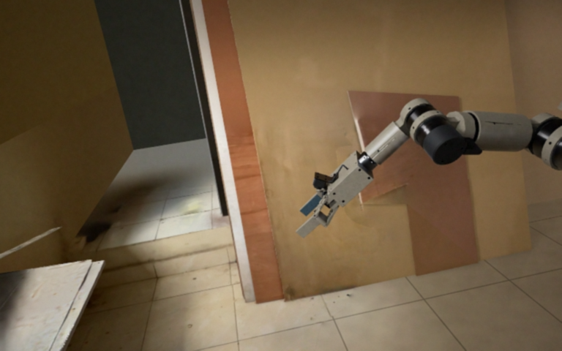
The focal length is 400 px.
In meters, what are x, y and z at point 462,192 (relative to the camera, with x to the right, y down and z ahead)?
(0.824, 0.078, 1.805)

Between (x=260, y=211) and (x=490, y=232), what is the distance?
42.47 inches

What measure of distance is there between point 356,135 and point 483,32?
2.400 feet

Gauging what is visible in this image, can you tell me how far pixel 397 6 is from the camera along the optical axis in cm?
169.7

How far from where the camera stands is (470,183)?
1821 mm

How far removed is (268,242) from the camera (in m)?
1.76

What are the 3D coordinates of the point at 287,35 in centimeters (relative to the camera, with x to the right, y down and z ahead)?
(2.6, -58.0, 164.7)

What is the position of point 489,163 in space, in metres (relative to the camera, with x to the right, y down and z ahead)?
(0.954, -0.055, 1.824)

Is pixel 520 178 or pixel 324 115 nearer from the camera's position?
pixel 324 115

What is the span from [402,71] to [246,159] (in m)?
0.78

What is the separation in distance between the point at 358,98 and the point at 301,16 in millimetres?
416

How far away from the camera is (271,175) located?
1695 millimetres

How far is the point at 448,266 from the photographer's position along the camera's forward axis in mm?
1829

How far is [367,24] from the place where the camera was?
5.537ft

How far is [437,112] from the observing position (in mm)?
650

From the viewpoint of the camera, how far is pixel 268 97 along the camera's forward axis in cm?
166.1

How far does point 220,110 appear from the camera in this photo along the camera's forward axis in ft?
5.58

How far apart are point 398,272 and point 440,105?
771 mm

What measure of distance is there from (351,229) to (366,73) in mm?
681

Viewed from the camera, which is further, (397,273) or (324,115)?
(397,273)

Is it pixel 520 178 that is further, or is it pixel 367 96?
pixel 520 178
